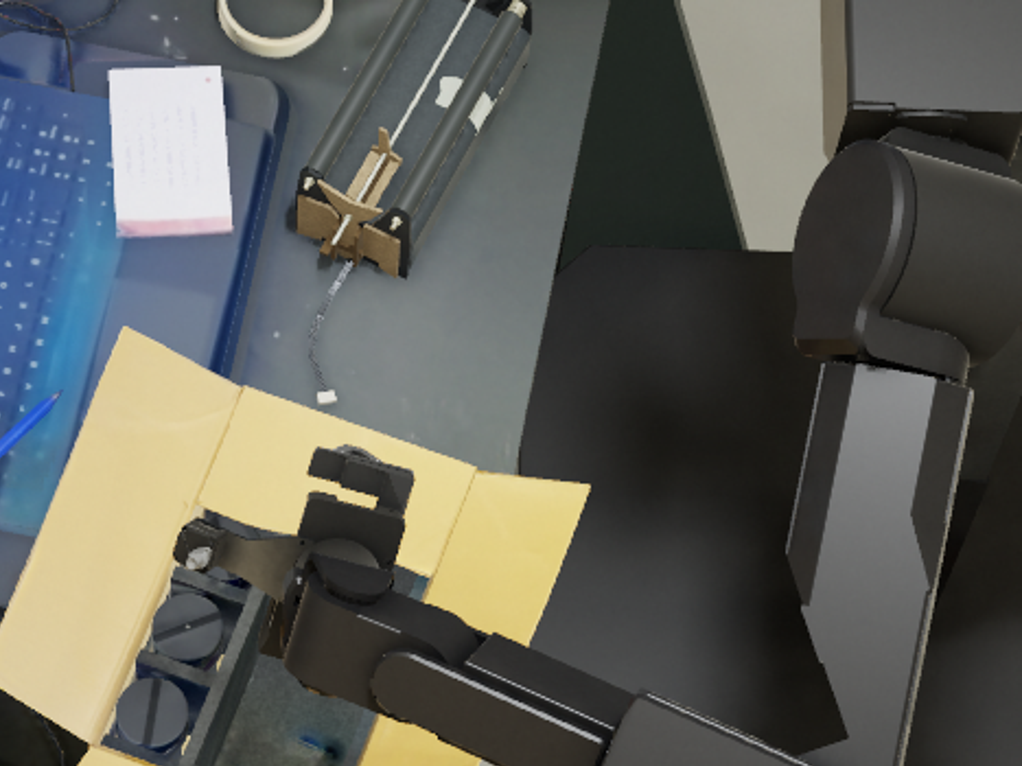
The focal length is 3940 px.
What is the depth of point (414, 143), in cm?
291.0
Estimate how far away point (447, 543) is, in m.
2.692
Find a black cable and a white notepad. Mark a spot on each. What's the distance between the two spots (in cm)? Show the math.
Black cable: at (324, 397), depth: about 287.8 cm
White notepad: at (191, 173), depth: about 291.4 cm
Difference in the image plane: about 19.2 cm
Depth difference = 291.4 - 287.8 = 3.6 cm
Total distance = sqrt(difference in the image plane^2 + depth difference^2) = sqrt(19.2^2 + 3.6^2) = 19.5 cm
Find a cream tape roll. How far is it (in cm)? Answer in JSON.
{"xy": [298, 42], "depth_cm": 299.0}
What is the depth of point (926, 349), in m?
2.373
